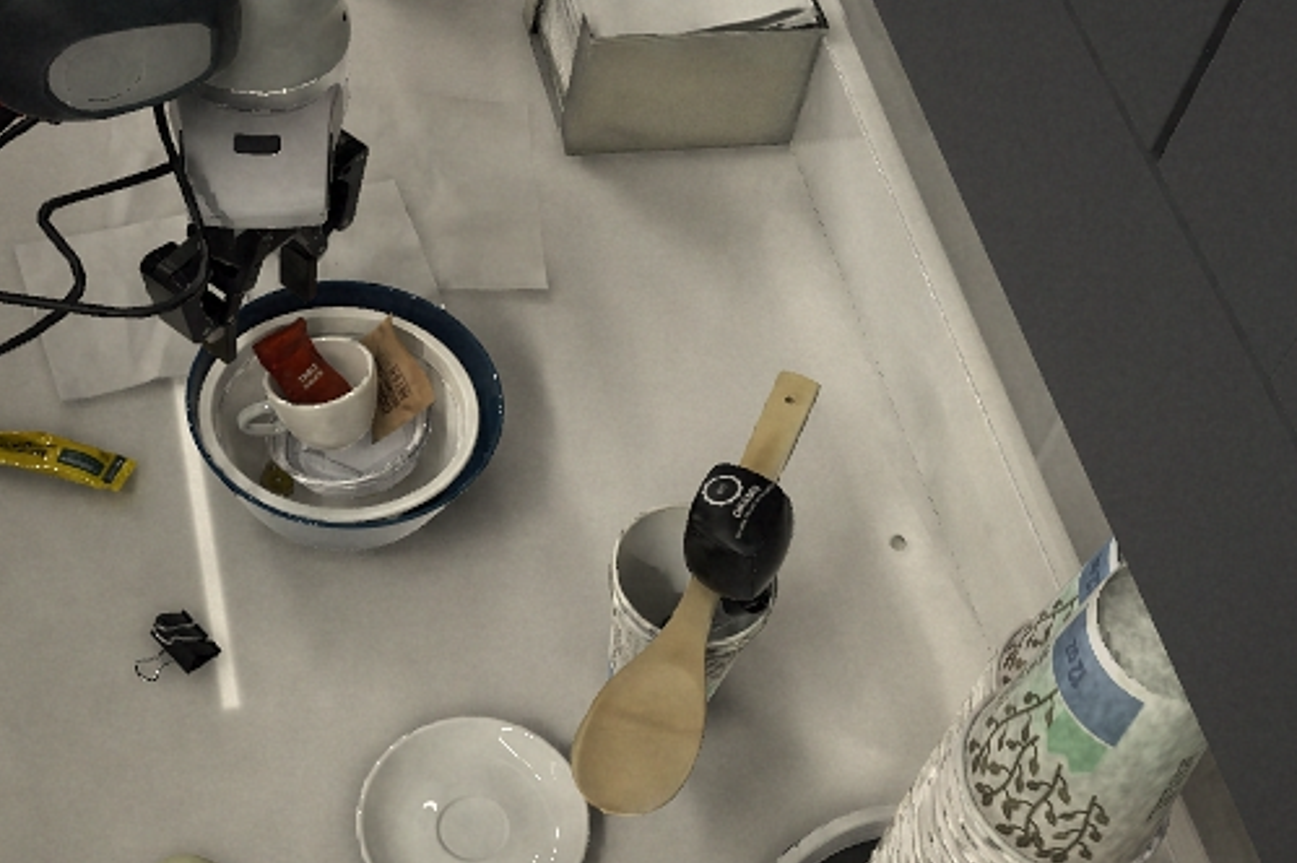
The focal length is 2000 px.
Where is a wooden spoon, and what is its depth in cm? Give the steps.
Location: (643, 731)
Edge pixels: (617, 673), (704, 731)
Apparent size = sqrt((704 - 617)^2 + (731 - 673)^2) = 105 px
Physical size ≈ 5.2 cm
Depth = focal length * physical size / apparent size = 2000 * 5.2 / 105 = 99.0 cm
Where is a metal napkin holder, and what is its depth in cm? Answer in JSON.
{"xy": [674, 71], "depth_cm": 134.3}
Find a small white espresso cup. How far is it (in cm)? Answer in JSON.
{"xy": [357, 370], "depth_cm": 117.1}
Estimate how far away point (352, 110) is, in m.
1.358
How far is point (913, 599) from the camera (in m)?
1.225
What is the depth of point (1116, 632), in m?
0.710
